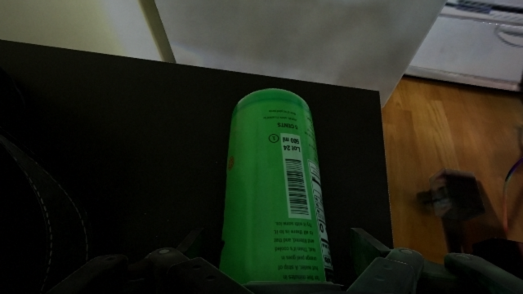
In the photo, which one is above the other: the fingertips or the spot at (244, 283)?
the fingertips
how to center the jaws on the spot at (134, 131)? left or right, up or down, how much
0.135m left, 0.078m up
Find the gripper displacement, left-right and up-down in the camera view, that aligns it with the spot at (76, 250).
0.136m left, 0.011m down
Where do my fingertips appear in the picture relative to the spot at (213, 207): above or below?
below
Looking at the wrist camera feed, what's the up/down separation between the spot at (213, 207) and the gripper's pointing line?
0.011m up
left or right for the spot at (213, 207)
left
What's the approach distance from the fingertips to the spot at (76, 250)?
~0.009m
